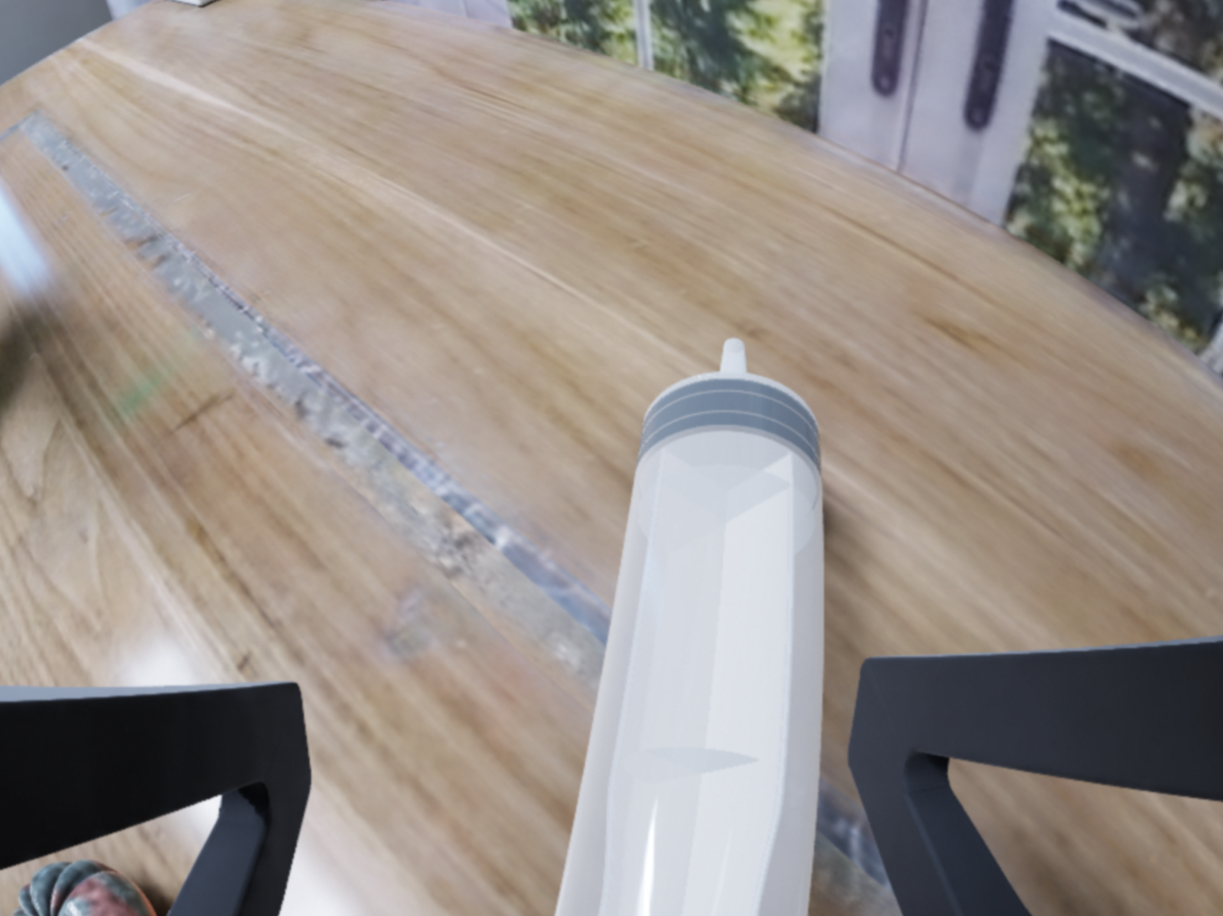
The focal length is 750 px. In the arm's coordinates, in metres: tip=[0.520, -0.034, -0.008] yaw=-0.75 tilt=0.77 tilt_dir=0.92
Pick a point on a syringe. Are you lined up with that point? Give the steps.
Syringe: at (682, 908)
Going straight down, the gripper lands at: (592, 808)
Gap right in the picture ≈ 0.014 m
Gap up in the picture ≈ -0.020 m
Picture right, in the arm's axes = (cos(yaw), sin(yaw)) = (cos(-0.75), sin(-0.75)) = (0.732, -0.682)
Picture up, in the arm's axes = (-sin(yaw), cos(yaw)) = (0.682, 0.732)
Move = gap right · picture right + gap up · picture up = 0.014 · (0.732, -0.682) + (-0.020) · (0.682, 0.732) = (-0.003, -0.024) m
Target = tip + move = (0.520, -0.034) + (-0.003, -0.024) = (0.517, -0.058) m
Length of the move = √((-0.003)² + (-0.024)²) = 0.024 m
Lined up (within 0.02 m)? 0.024 ≥ 0.02, so no
